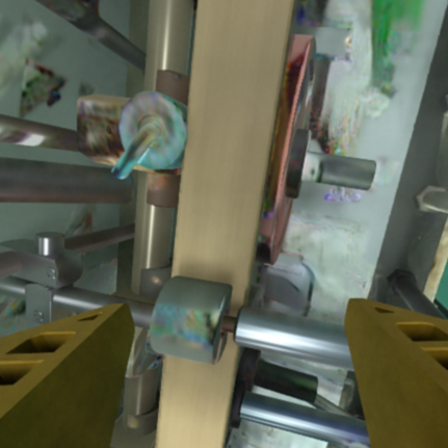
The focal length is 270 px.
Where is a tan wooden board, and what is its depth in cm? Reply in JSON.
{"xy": [211, 221], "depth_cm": 17.9}
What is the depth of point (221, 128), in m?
0.166
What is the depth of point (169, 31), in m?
0.321
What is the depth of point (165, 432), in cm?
22.4
